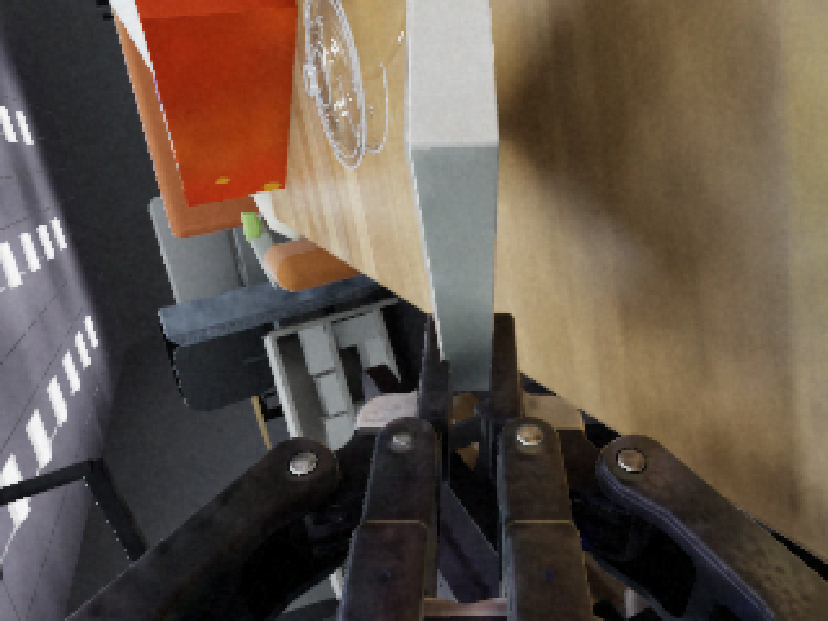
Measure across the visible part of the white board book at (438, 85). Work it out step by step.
Real span ≈ 1.2 cm
Edges: (404, 85), (496, 85)
Span in the image = 496 - 404 = 92 px
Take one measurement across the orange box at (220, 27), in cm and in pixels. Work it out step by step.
Real span ≈ 9.6 cm
Edges: (148, 46), (297, 7)
Span in the image = √((297 - 148)² + (46 - 7)²) = 154 px
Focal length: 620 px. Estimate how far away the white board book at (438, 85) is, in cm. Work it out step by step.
Distance from the camera = focal length · real span / span in the image = 620 · 1.2 / 92 = 8.1 cm
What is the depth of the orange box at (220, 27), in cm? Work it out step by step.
Distance from the camera = focal length · real span / span in the image = 620 · 9.6 / 154 = 38.6 cm
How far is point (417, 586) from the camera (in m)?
0.09
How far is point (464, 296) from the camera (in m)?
0.11
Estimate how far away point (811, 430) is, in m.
0.12
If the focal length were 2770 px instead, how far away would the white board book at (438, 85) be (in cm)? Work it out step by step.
Distance from the camera = focal length · real span / span in the image = 2770 · 1.2 / 92 = 36.1 cm
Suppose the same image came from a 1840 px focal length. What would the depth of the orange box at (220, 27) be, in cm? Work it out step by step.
Distance from the camera = focal length · real span / span in the image = 1840 · 9.6 / 154 = 114.7 cm
